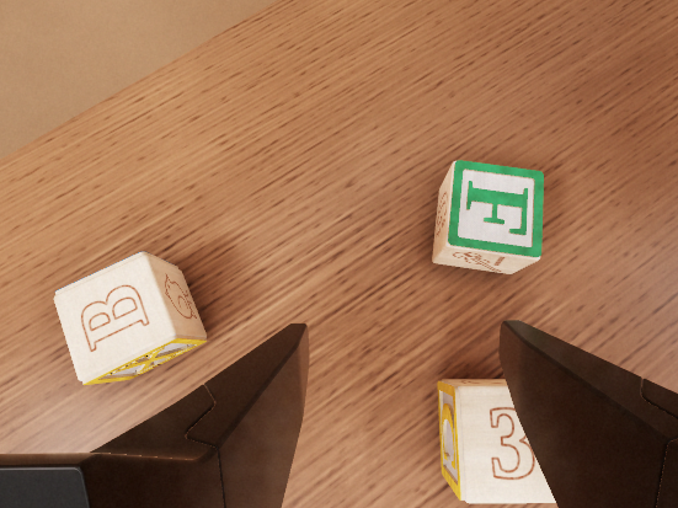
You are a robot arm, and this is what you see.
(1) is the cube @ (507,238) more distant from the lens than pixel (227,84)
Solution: nope
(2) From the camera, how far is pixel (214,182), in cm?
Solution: 17.7 cm
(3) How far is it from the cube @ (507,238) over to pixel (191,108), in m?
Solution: 0.135 m
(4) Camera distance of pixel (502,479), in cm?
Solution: 12.4 cm
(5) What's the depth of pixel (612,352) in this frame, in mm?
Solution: 157 mm
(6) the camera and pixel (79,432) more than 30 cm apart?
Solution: nope
